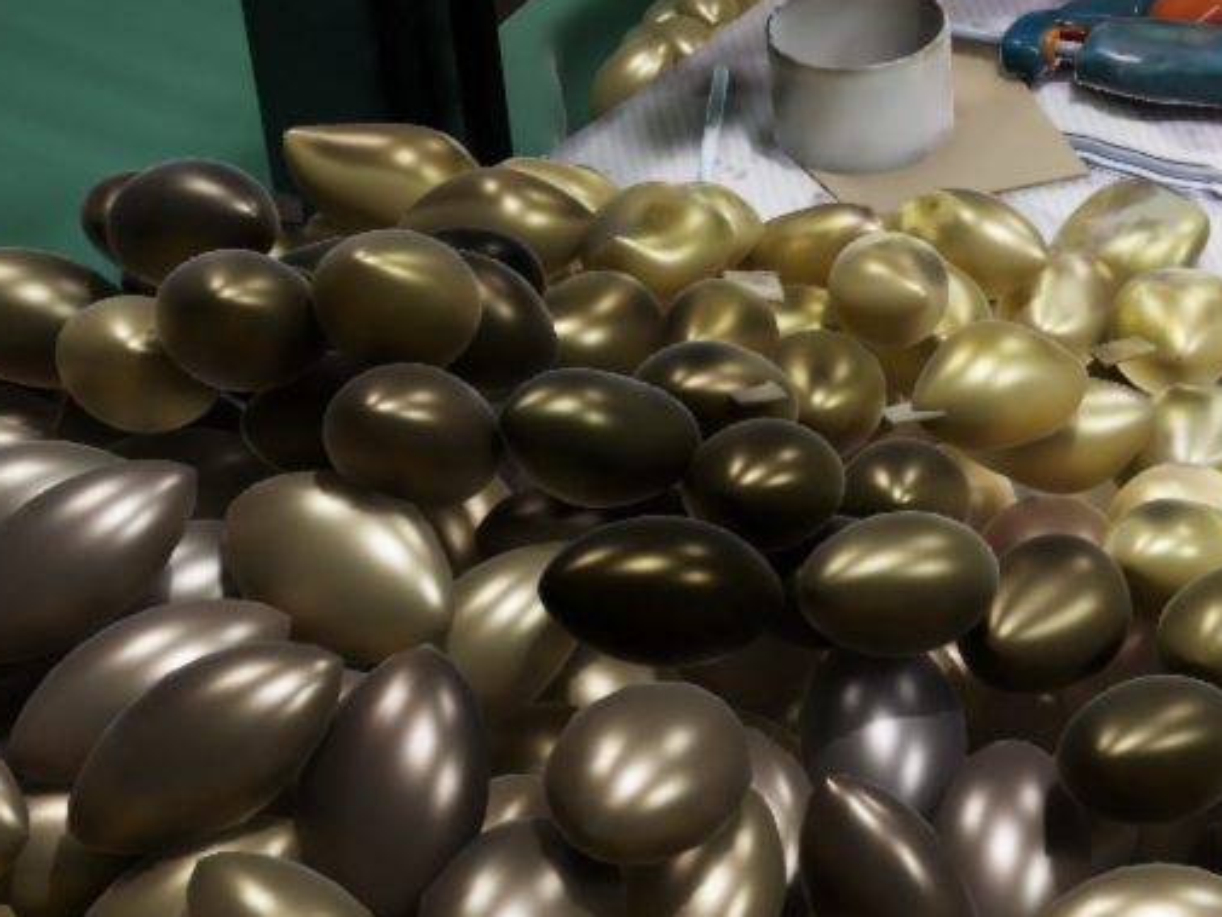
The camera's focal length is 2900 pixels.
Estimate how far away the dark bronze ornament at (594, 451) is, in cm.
88.9
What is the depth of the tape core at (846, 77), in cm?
137.0
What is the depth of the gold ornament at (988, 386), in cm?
107.8
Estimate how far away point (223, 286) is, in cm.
86.8
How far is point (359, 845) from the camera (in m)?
0.773
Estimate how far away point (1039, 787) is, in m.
0.880
